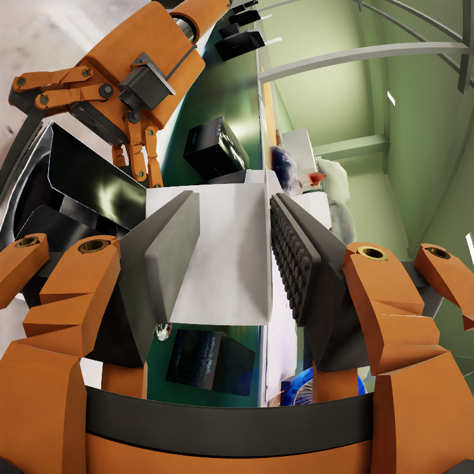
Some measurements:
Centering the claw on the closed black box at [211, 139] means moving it 3.8 cm to the left and 3.9 cm up.
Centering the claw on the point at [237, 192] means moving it 0.2 cm to the right and 0.6 cm up.
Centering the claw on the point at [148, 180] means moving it 6.5 cm to the left and 0.7 cm up.
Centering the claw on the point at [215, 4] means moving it 2.0 cm to the left and 18.7 cm up.
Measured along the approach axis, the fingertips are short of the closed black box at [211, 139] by 28.4 cm.
